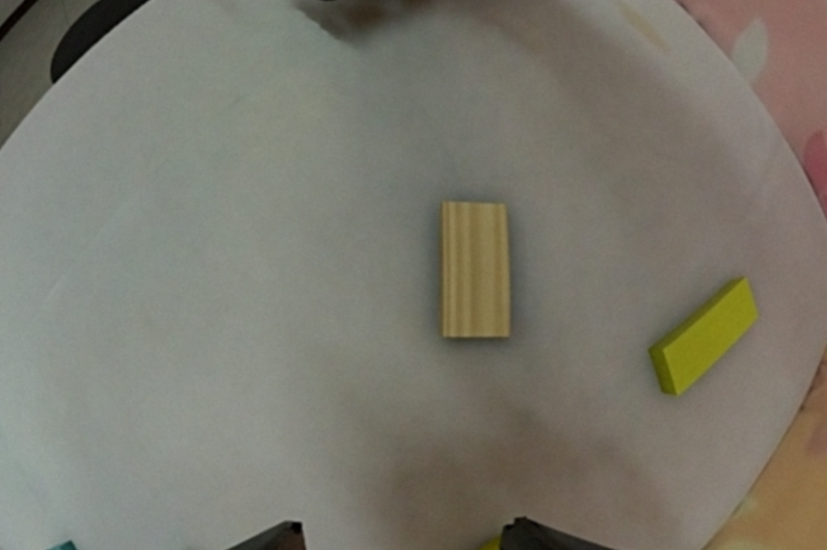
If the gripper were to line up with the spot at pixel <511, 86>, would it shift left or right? right
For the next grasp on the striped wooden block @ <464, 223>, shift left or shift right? For the striped wooden block @ <464, 223>, it's right.
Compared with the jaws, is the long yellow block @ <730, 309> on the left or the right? Right, that's it.
